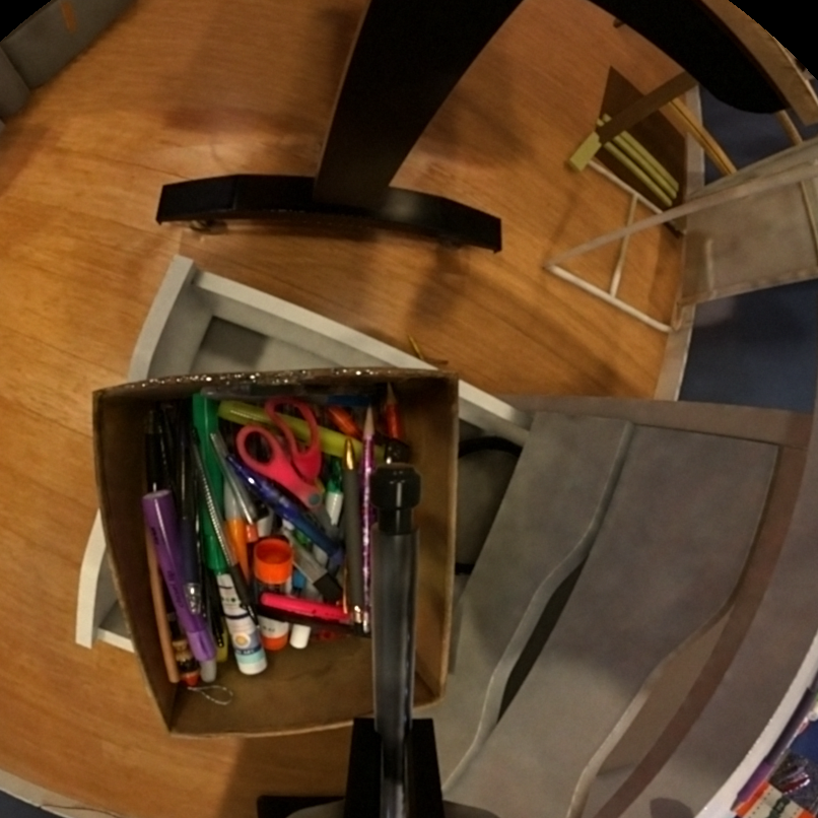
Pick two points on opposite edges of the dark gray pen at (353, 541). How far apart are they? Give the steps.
Physical size ≈ 13.1 cm
Endpoints: (352, 443), (354, 632)
Apparent size = √((354 - 352)² + (632 - 443)²) = 189 px
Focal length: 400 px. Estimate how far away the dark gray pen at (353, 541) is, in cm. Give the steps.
Distance = focal length × physical size / apparent size = 400 × 13.1 / 189 = 27.7 cm
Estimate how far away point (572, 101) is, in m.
0.758
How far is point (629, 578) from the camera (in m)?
0.189
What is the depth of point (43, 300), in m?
0.534
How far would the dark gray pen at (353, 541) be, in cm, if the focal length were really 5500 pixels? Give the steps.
Distance = focal length × physical size / apparent size = 5500 × 13.1 / 189 = 381.2 cm
